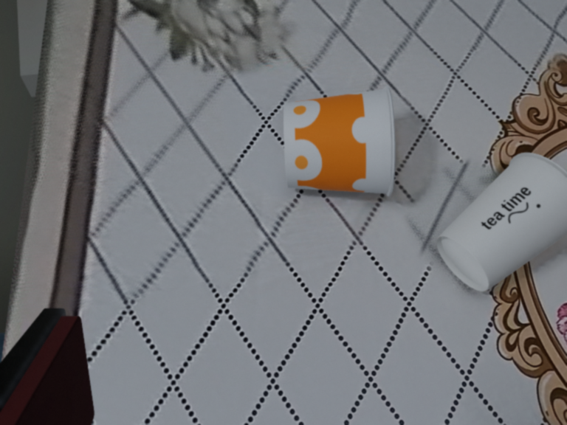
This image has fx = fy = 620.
Q: The white paper cup at (523, 198) is how far from the camera (centimeters)? Leave out the unit.
A: 42.7
Q: Find the difference in distance from the camera, the spot at pixel (461, 236) versus the spot at pixel (67, 336). In centimeters, please. Leave out the unit.
A: 32.8
Q: How far does the camera sit from the spot at pixel (550, 194) (centimeters)? Leave out the unit.
A: 42.6
Q: How far is the spot at pixel (447, 257) from me, looking through this camera (centimeters)? Leave out the unit.
A: 46.6
Q: Tell me how far into the scene the spot at pixel (385, 156) sits, measured from the camera. In centimeters, please. Leave out the unit.
A: 43.1
